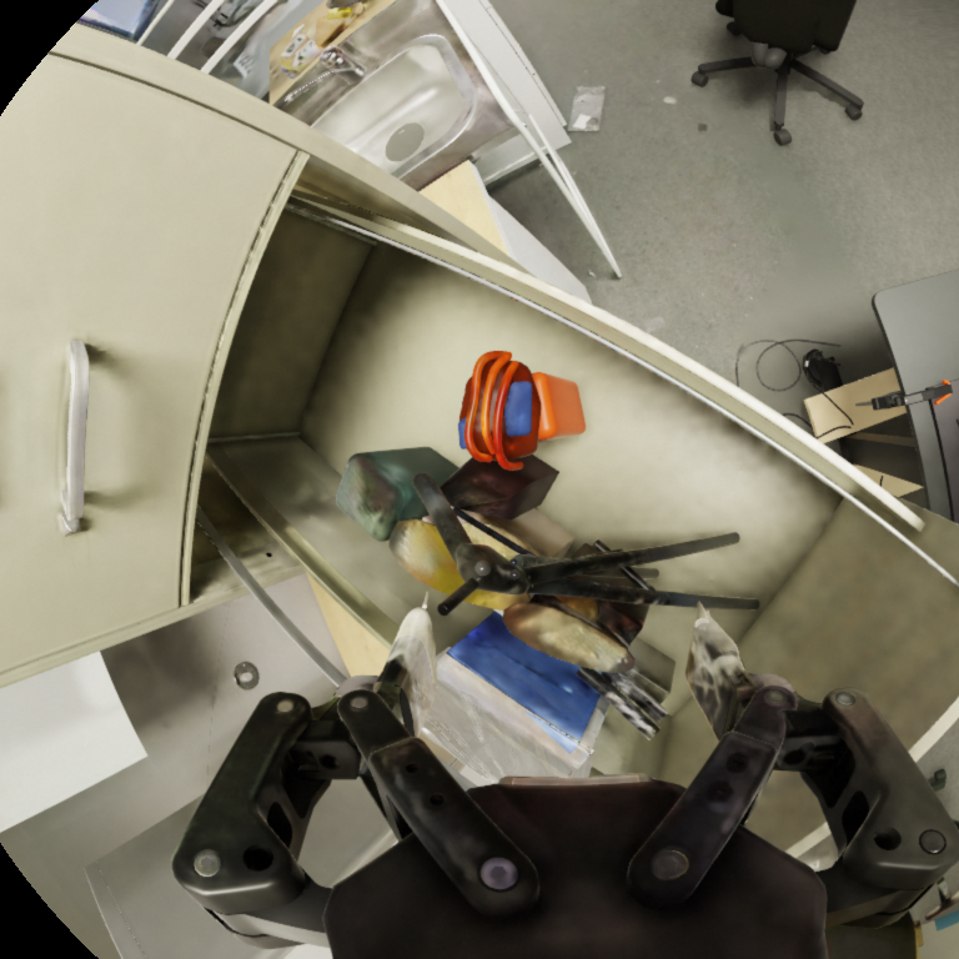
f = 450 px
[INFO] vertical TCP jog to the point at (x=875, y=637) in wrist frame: down by 58 millimetres
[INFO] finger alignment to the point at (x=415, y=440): left by 166 millimetres; up by 13 millimetres
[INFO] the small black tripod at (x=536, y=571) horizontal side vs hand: left
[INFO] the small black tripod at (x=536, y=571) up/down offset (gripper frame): down by 36 millimetres
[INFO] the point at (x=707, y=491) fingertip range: 306 millimetres
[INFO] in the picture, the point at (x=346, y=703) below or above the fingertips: below
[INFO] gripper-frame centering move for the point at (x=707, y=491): right by 152 millimetres; down by 23 millimetres
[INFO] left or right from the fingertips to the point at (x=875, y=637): right
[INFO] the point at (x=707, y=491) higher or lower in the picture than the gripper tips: higher
